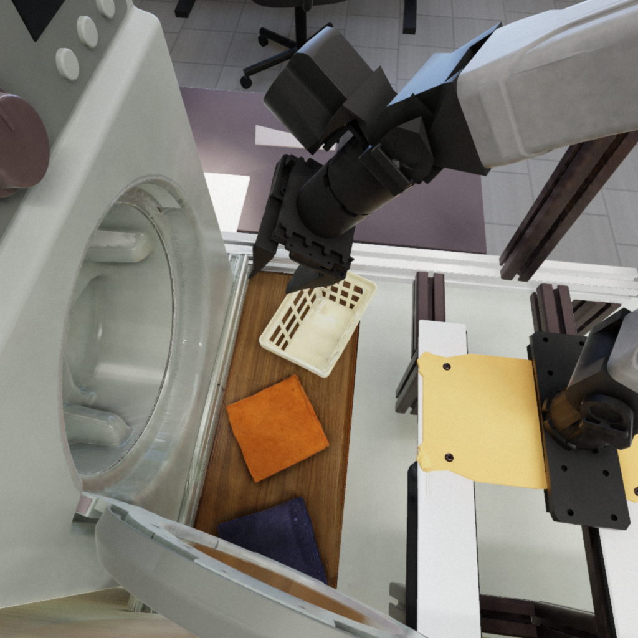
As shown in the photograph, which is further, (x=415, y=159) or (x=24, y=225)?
(x=415, y=159)

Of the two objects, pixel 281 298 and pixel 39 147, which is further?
pixel 281 298

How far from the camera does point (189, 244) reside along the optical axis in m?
0.467

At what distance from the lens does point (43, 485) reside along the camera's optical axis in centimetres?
24.0

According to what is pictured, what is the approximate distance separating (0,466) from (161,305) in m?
0.302

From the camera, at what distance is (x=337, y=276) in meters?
0.425

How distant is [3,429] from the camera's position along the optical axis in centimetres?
20.7

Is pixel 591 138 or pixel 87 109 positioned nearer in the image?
pixel 591 138

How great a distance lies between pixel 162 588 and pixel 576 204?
1.712 ft

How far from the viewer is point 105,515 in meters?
0.253

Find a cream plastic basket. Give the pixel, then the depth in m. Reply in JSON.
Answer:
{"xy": [321, 351], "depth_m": 0.610}

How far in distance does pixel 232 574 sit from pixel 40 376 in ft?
0.458

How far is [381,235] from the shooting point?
87.2 centimetres

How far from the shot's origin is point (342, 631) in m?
0.188

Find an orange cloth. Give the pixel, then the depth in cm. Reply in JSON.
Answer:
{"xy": [273, 428], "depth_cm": 54.8}

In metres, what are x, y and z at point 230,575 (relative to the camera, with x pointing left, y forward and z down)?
(0.040, 0.199, 0.116)

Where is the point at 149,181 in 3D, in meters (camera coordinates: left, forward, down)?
(0.130, 0.336, -0.105)

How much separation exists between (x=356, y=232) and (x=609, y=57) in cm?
69.1

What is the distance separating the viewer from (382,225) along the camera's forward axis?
0.883m
